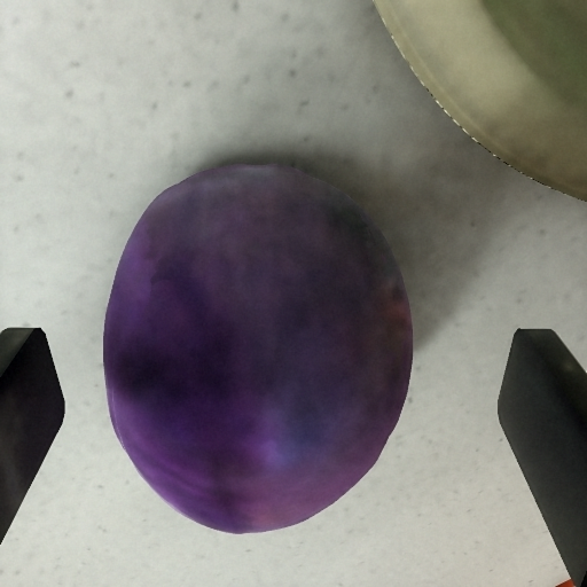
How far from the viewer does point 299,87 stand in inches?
5.00

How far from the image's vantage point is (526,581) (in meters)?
0.247

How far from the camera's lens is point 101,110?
0.127 meters

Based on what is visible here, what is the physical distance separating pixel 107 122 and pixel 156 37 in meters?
0.022

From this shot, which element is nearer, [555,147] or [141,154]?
[555,147]

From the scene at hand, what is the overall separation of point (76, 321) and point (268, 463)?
0.084m

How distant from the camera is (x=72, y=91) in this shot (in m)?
0.124

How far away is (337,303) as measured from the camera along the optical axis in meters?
0.098

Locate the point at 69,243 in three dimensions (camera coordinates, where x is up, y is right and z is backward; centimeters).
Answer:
(1.3, -5.8, -14.5)

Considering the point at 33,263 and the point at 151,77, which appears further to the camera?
the point at 33,263

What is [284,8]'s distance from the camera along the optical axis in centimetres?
11.8

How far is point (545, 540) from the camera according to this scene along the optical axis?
23.0cm

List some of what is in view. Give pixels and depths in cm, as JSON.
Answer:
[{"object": "purple plum", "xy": [311, 390], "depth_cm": 9.7}]

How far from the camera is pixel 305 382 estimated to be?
3.79 inches

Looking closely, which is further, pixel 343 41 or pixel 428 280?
pixel 428 280

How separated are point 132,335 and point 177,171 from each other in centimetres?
4.9

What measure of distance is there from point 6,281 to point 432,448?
14.6 centimetres

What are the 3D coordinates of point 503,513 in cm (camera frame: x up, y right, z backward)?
(-8.6, 8.3, -21.9)
